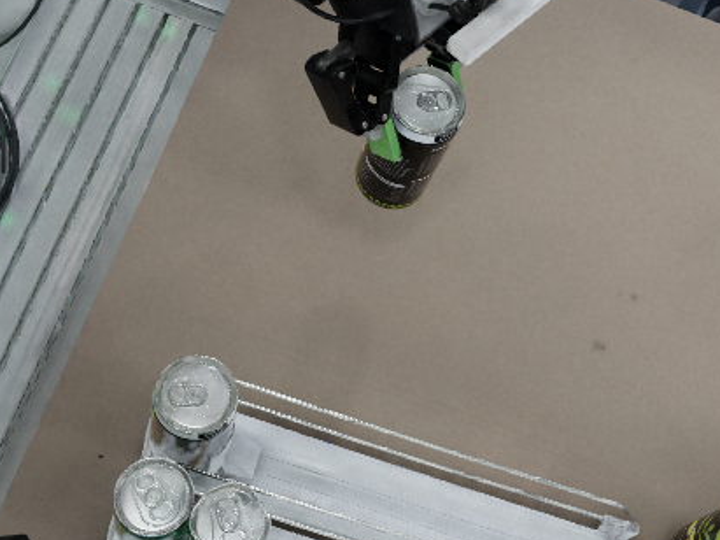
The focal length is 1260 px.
Is the spot at (559, 197) more remote from the camera than the green can at (163, 516)?
yes
Is the spot at (118, 439) more remote from the camera than the spot at (713, 151)?
no
Is the black can at (426, 111) more remote from the camera than the spot at (244, 356)?
no
What's the length of the vector from the black can at (426, 111) to the white can rack at (384, 495)?
30.9 cm
whats closer to the camera the spot at (684, 179) or the white can rack at (384, 495)
the white can rack at (384, 495)
What's the range from the camera to the spot at (342, 298)?
104.4 cm
How far away from the viewer does the spot at (391, 295) sit?
105.2 cm
What's the straight distance from the green can at (163, 516) over to the spot at (391, 295)?
30.7 cm
